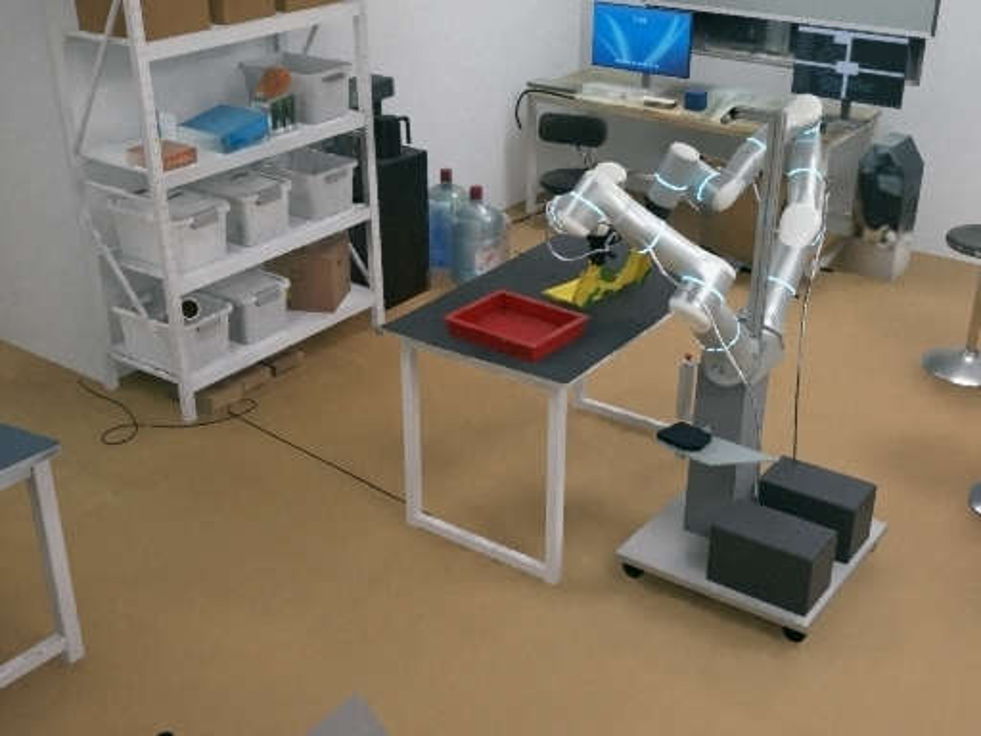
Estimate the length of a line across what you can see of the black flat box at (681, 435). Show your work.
Actual size ≈ 13.8 cm
Opposite edges: (665, 428), (706, 446)
Size in the image = √((706 − 665)² + (446 − 428)²) = 45 px
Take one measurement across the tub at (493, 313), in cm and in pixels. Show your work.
Actual size ≈ 35.9 cm
Opposite edges: (460, 308), (568, 341)
Size in the image = √((568 − 460)² + (341 − 308)²) = 113 px
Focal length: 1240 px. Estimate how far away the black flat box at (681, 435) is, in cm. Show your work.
Distance from the camera = focal length × actual size / size in the image = 1240 × 13.8 / 45 = 380.3 cm
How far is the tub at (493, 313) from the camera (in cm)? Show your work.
Distance from the camera = focal length × actual size / size in the image = 1240 × 35.9 / 113 = 393.9 cm
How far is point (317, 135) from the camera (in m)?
5.027
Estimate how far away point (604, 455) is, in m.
4.616
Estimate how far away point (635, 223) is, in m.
3.226
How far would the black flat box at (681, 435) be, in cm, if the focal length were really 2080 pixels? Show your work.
Distance from the camera = focal length × actual size / size in the image = 2080 × 13.8 / 45 = 637.9 cm
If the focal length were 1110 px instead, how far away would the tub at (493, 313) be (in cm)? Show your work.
Distance from the camera = focal length × actual size / size in the image = 1110 × 35.9 / 113 = 352.6 cm
